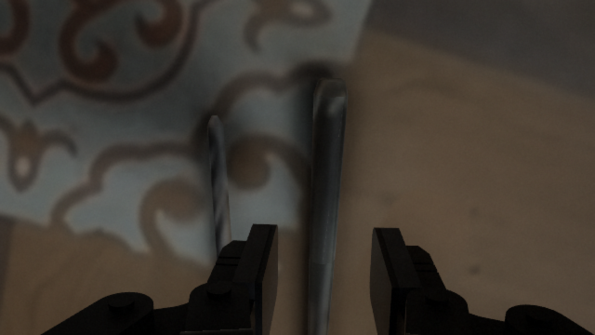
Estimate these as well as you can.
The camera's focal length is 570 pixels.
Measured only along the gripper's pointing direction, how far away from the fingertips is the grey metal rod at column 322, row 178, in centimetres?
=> Around 2.9 centimetres to go.
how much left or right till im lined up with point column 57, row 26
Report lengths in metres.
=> Maybe 0.083 metres to the left.
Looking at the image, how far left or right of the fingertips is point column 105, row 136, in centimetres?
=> Approximately 7.1 centimetres to the left.
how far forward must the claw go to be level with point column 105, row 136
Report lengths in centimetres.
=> 3.7 centimetres along the approach axis.
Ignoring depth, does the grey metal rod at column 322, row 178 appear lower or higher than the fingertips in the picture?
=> The grey metal rod at column 322, row 178 is higher in the picture.
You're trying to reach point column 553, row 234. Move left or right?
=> Should be right.
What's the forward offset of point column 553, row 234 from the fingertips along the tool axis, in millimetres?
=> About 39 millimetres, forward only.
